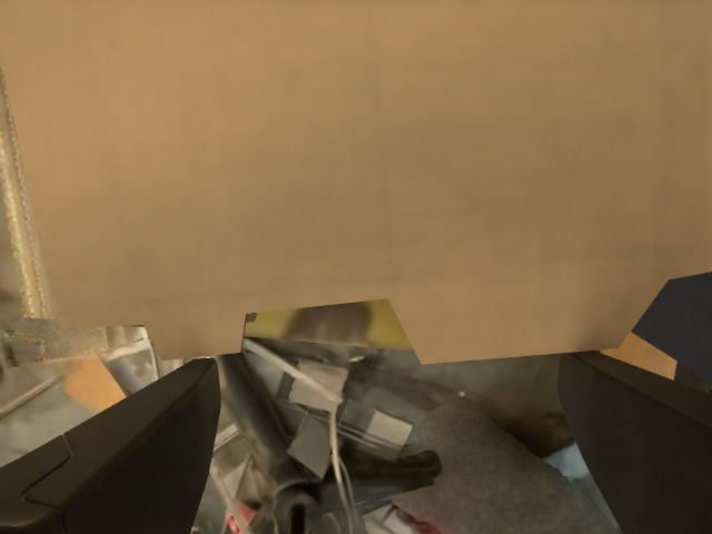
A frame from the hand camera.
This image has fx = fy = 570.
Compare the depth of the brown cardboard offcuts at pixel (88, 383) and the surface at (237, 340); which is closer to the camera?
surface at (237, 340)
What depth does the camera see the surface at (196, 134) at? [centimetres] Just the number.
9.2
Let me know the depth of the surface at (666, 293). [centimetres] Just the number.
26.6
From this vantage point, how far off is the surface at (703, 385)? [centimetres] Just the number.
94.9
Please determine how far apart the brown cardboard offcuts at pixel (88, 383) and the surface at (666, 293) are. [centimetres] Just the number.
83.3
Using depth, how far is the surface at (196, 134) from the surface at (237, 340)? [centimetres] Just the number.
3.6
